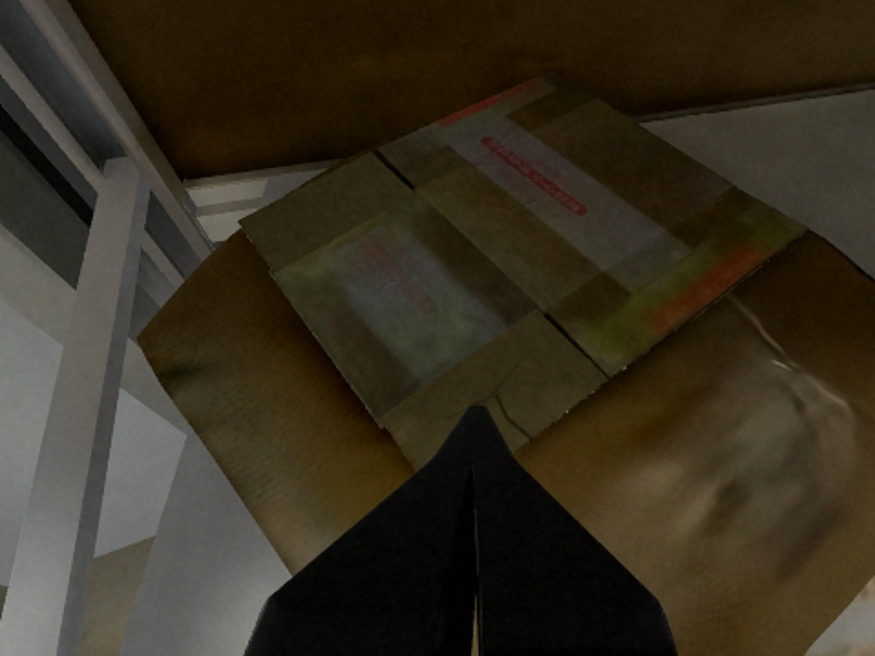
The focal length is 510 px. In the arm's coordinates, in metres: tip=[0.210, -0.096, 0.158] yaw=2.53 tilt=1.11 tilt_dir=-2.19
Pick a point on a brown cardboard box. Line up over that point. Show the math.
Brown cardboard box: at (534, 223)
Spot straight below the gripper: (480, 503)
Gap right in the picture ≈ 0.027 m
Gap up in the picture ≈ 0.139 m
Picture right, in the arm's axes = (cos(yaw), sin(yaw)) = (cos(2.53), sin(2.53)) = (-0.819, 0.574)
Picture up, in the arm's axes = (-sin(yaw), cos(yaw)) = (-0.574, -0.819)
Move = gap right × picture right + gap up × picture up = 0.027 × (-0.819, 0.574) + 0.139 × (-0.574, -0.819) = (-0.102, -0.098) m
Goal = tip + move = (0.210, -0.096) + (-0.102, -0.098) = (0.108, -0.194) m
Distance to move = √((-0.102)² + (-0.098)²) = 0.141 m
Lined up before the move (within 0.02 m)? 0.141 ≥ 0.02, so no
